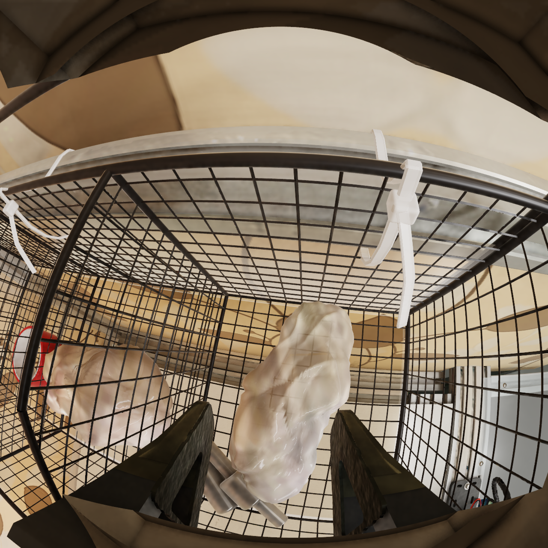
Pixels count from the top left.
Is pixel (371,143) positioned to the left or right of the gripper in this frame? right
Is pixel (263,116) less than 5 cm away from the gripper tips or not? no
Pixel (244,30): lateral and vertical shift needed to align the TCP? left: 0.9 cm; up: 12.8 cm
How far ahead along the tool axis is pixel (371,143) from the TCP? 2.5 cm
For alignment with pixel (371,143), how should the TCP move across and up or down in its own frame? right: 3.0 cm; up: 9.4 cm
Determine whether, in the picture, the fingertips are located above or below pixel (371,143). below
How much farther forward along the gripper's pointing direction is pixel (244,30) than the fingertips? 1.5 cm
